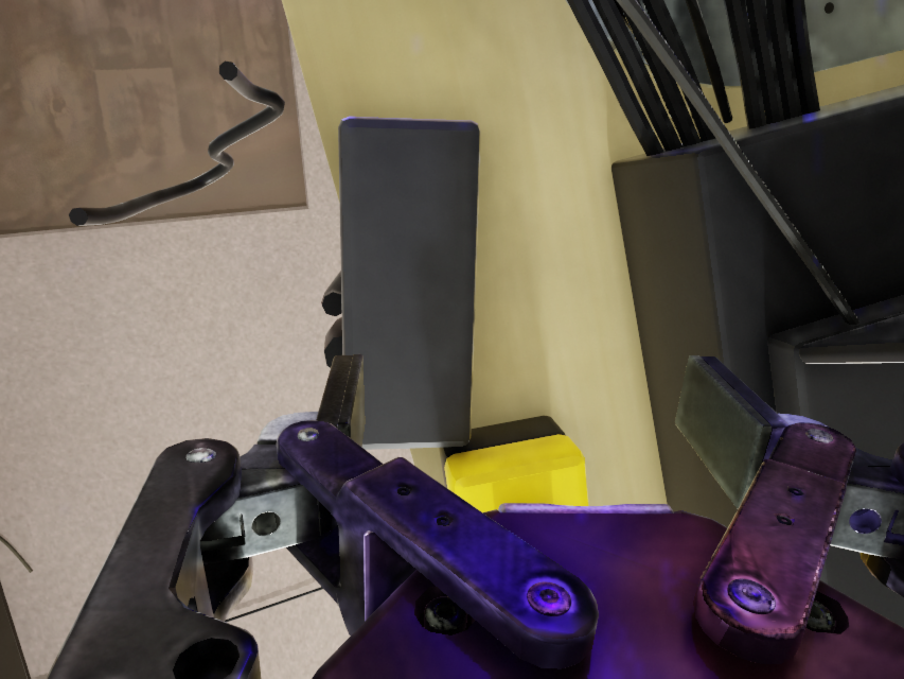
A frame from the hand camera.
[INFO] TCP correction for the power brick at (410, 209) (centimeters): left by 3, up by 3
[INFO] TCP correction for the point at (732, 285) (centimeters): right by 10, up by 0
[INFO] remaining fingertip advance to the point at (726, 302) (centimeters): 7
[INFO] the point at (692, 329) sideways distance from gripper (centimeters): right by 10
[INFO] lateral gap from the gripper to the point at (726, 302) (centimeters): right by 10
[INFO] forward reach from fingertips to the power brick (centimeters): 12
